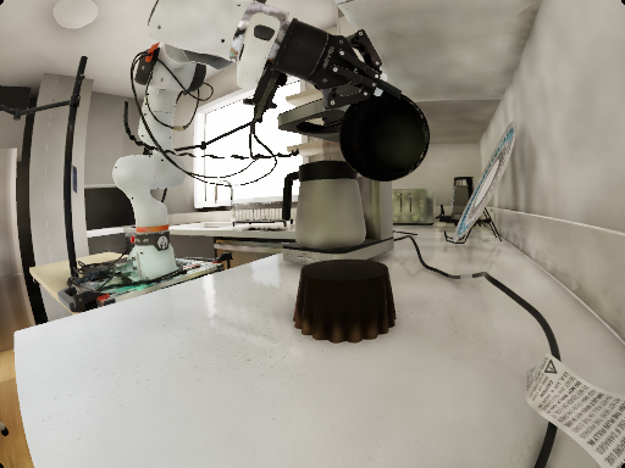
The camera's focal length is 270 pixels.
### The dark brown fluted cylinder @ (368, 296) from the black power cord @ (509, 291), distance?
14.5 cm.

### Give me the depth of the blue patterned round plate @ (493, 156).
78.9 cm.

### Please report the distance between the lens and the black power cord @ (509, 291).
20.8 cm.

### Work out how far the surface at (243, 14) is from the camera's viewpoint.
22.1 cm.

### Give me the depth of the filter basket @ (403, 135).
43.8 cm.

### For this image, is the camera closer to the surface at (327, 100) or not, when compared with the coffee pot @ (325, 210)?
Yes.

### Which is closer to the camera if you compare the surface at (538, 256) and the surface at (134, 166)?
The surface at (538, 256).

